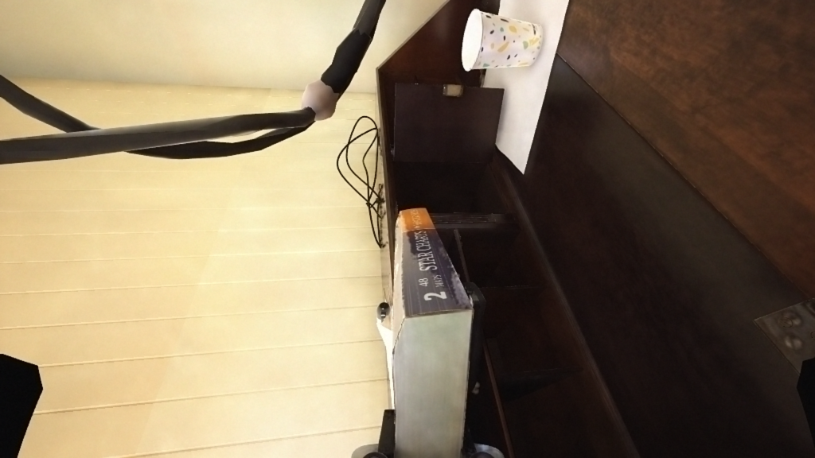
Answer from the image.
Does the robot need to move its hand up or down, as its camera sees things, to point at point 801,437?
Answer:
down
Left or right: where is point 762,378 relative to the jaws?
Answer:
right
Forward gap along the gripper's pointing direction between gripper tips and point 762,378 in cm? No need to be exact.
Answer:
6
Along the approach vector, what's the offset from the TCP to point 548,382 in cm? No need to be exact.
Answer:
29
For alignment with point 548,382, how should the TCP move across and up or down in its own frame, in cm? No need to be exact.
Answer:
21 to the right, 10 down
